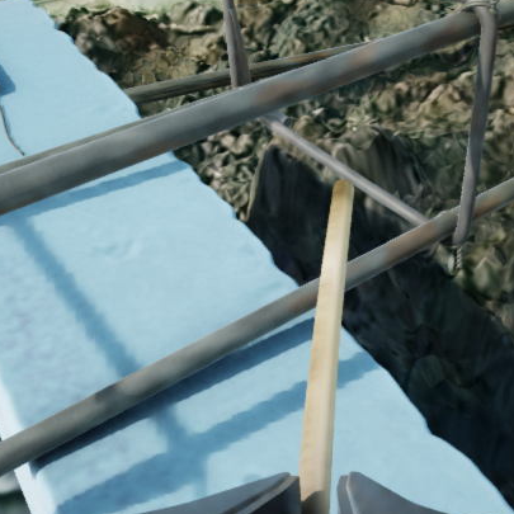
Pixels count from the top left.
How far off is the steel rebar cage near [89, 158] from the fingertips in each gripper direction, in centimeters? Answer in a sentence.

Head 5.2 cm to the left, 2.0 cm up and 7.4 cm forward.

